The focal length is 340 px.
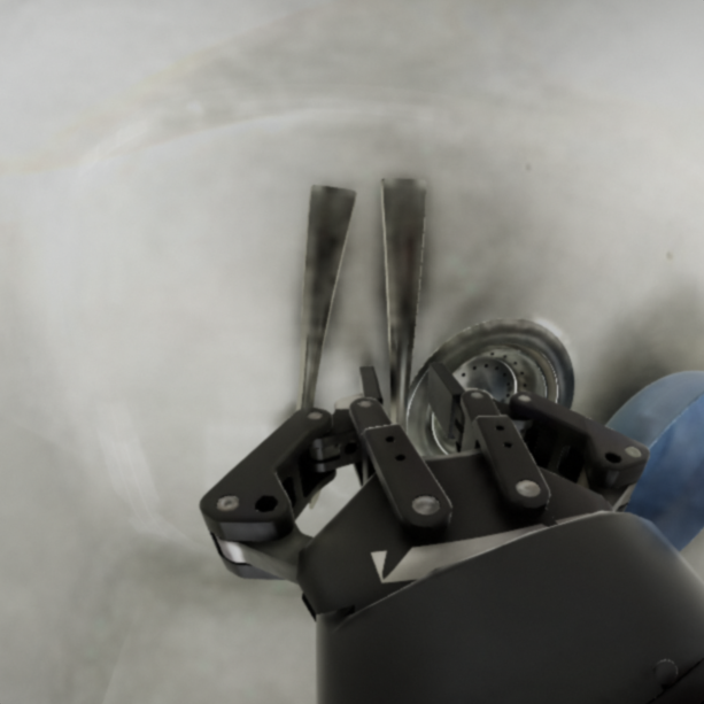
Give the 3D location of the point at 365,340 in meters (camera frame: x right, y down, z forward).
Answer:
(0.007, -0.006, 0.167)

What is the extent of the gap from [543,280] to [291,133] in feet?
0.47

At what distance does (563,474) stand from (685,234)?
0.20 metres

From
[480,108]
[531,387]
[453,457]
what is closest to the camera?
[453,457]

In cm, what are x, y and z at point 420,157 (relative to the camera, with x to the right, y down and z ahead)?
(3.1, -8.6, 13.4)

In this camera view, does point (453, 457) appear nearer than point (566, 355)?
Yes

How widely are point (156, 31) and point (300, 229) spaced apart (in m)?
0.11

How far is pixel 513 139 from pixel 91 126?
0.646 ft

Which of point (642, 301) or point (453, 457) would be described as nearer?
point (453, 457)

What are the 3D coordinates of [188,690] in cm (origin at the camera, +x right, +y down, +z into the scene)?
(-10.9, 22.8, 13.0)

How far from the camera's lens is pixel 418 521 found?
0.06 meters

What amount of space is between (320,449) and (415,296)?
7.9cm

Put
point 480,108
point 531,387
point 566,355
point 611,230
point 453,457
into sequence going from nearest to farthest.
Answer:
point 453,457 < point 480,108 < point 611,230 < point 566,355 < point 531,387

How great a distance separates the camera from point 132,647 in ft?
0.45

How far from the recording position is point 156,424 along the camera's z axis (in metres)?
0.17

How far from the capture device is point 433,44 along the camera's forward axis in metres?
0.09

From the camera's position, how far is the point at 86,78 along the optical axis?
0.251ft

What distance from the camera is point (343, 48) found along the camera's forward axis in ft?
0.31

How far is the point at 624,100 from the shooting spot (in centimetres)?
8.7

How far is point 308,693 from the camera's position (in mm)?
144

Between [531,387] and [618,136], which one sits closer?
[618,136]

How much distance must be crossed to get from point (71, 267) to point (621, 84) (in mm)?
268

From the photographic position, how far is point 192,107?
4.42 inches
